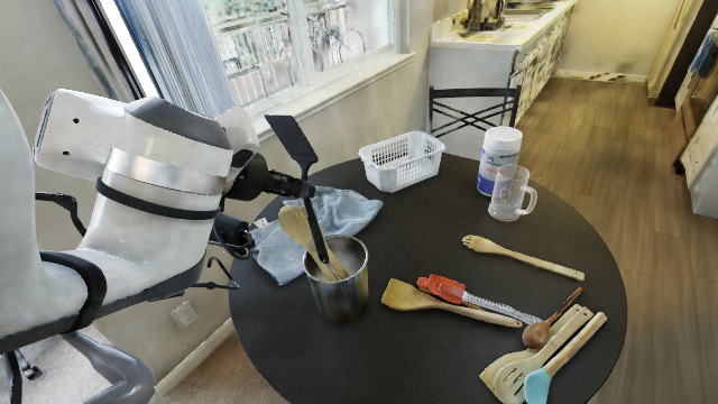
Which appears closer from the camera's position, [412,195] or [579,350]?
[579,350]

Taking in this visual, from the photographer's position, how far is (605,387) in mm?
1260

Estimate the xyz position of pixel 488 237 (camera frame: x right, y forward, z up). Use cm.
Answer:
(37.7, 92.5, -10.3)

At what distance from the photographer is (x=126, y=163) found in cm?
25.3

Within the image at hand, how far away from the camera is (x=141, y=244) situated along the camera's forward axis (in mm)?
259

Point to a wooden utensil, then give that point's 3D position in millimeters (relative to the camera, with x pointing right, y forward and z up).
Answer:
(472, 245), at (321, 897, -122)

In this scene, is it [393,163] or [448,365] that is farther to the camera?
[393,163]

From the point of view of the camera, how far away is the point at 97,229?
0.259m

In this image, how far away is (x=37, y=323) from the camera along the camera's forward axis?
0.159 m

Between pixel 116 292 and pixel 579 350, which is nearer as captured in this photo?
pixel 116 292

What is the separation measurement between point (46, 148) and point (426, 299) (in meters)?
0.708

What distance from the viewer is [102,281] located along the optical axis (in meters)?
0.199

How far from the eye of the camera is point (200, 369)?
4.795 ft

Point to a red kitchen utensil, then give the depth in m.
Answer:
[448, 292], 0.749 m

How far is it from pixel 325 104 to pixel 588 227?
1.259 meters

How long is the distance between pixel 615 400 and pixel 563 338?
93.2 centimetres

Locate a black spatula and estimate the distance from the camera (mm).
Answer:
(305, 157), 551 mm

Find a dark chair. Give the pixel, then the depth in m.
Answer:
[514,93], 1.558 m

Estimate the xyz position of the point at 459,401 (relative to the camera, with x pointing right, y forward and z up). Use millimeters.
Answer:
(188, 595, -372)

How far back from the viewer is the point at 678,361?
1.311 metres

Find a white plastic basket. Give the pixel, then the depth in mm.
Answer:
[383, 173], 1091 mm

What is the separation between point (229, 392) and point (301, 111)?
128.8cm
